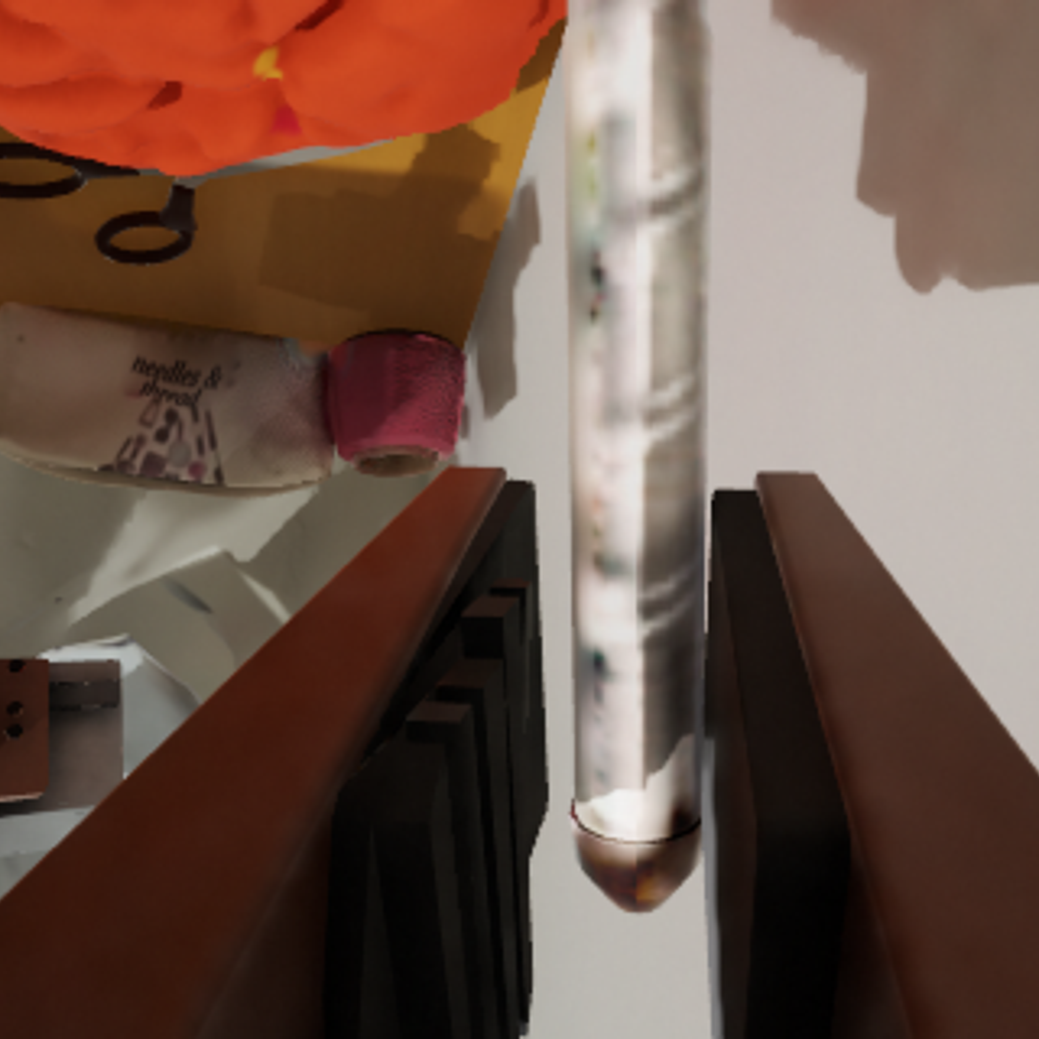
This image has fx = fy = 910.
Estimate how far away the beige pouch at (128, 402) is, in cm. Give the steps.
True size: about 11.2 cm
Edges: (118, 486), (140, 315)
Size in the image = sqrt((140 - 118)^2 + (486 - 315)^2) = 172 px
Depth = focal length * true size / size in the image = 910 * 11.2 / 172 = 59.3 cm
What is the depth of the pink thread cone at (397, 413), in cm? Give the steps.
True size: about 10.6 cm
Edges: (397, 328), (397, 477)
Size in the image = 477 - 328 = 149 px
Depth = focal length * true size / size in the image = 910 * 10.6 / 149 = 64.7 cm
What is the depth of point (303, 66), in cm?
28.7
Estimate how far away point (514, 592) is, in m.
0.05
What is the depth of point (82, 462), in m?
0.53
